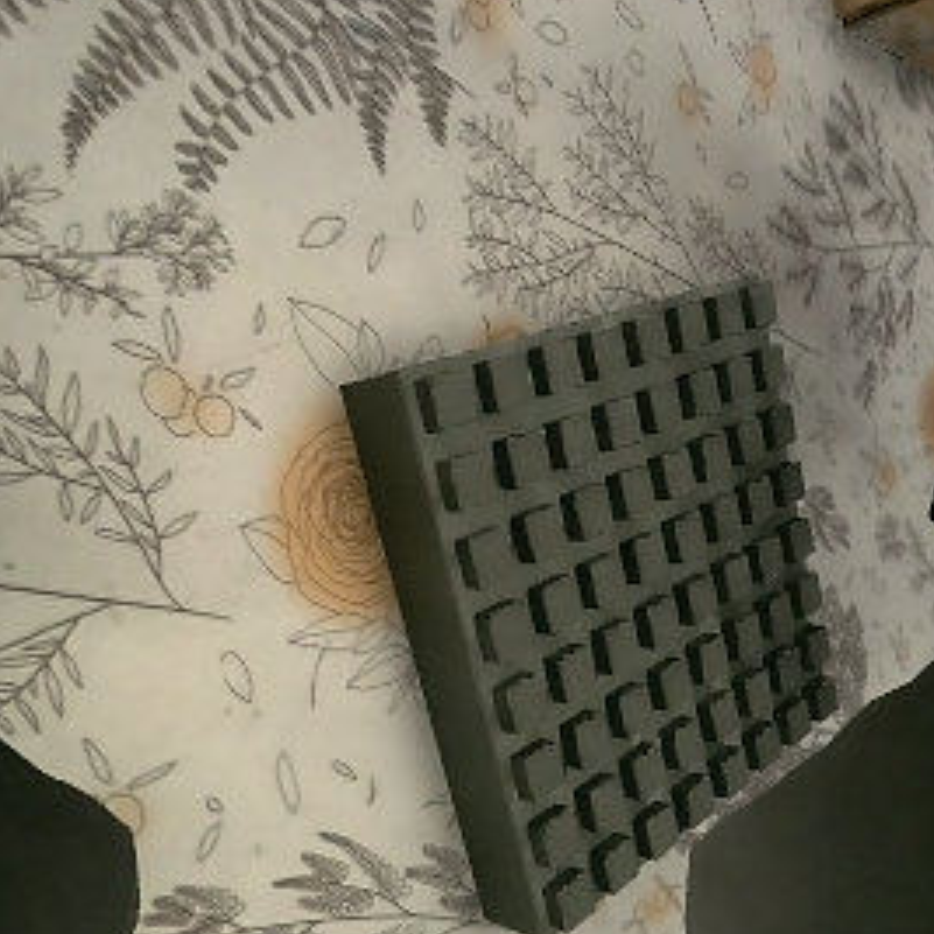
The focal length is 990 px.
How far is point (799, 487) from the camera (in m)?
0.273
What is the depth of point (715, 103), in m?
0.285
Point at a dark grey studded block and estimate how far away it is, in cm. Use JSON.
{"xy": [610, 589], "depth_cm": 22.4}
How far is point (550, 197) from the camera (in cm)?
24.3
